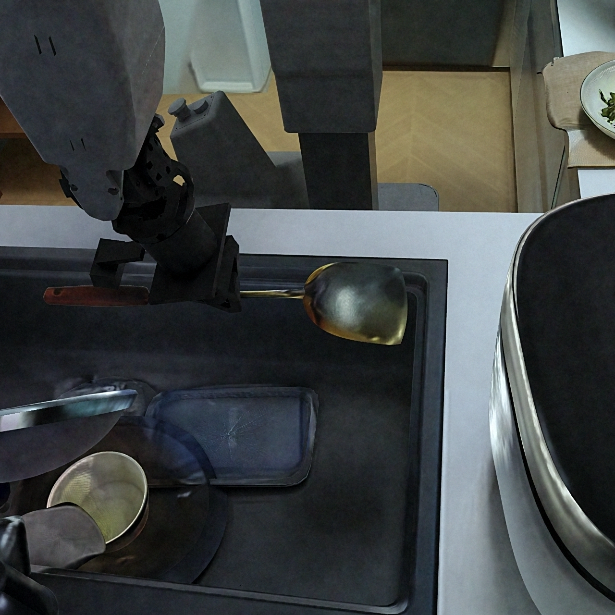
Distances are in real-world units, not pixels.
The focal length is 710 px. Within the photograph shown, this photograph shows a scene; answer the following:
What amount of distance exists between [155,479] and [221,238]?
1.170 feet

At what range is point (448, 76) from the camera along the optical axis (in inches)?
91.56

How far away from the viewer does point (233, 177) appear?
135.1 centimetres

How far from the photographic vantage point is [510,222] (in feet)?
2.707

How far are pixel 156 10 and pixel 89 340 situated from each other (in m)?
0.605

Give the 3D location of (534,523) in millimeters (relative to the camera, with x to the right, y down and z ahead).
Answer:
(141, 135, 440)

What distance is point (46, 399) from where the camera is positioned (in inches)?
38.05

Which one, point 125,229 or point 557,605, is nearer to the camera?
point 557,605

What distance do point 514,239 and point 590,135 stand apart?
0.662ft

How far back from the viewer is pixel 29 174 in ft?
7.444

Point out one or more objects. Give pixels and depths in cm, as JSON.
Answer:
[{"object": "metal spatula", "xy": [364, 302], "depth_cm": 69.5}]

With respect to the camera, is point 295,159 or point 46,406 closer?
point 46,406

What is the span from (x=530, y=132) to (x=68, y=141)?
133.7cm

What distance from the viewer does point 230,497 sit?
0.848 metres

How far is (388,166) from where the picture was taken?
6.859 feet

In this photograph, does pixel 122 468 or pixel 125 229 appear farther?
pixel 122 468

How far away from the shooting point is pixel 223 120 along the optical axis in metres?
1.277

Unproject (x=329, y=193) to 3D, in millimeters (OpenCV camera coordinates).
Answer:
(42, -214, 1328)
